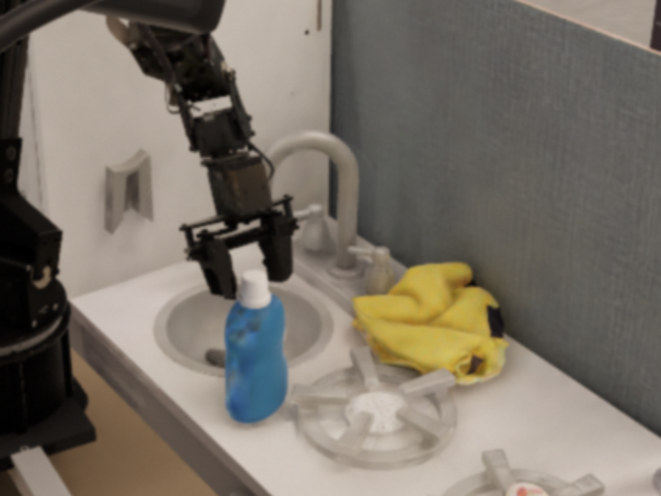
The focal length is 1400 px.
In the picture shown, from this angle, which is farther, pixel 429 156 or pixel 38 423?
pixel 429 156

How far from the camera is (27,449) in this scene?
0.876 m

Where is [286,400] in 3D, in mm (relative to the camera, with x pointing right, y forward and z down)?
(-37, 1173, 127)

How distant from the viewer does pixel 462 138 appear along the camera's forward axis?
1233mm

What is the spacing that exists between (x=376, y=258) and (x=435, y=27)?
0.214 meters

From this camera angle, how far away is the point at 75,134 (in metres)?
1.227

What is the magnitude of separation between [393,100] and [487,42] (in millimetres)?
155

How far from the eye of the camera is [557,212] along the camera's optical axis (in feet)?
3.802

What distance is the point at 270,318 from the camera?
1106 mm

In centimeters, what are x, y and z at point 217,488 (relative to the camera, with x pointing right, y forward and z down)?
(-9.4, 117.3, 20.0)

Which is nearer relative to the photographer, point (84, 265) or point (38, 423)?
point (38, 423)

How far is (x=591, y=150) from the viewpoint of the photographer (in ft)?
3.620

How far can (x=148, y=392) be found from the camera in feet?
4.046

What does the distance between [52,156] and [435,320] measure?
1.192 ft

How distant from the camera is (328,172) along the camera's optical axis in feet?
4.689

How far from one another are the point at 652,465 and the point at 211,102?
1.687 ft

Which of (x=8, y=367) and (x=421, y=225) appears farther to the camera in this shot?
(x=421, y=225)
